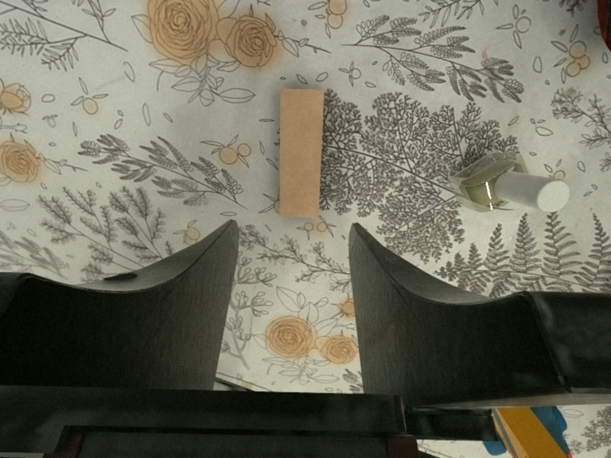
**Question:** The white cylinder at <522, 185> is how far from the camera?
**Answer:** Around 14.7cm

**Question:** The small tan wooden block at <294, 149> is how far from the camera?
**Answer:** Around 18.0cm

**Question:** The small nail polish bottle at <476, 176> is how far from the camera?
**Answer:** Around 17.6cm

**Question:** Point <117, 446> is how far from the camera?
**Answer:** Around 2.7cm

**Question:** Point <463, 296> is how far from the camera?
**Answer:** Around 6.5cm

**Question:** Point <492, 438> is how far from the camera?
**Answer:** Around 6.9cm

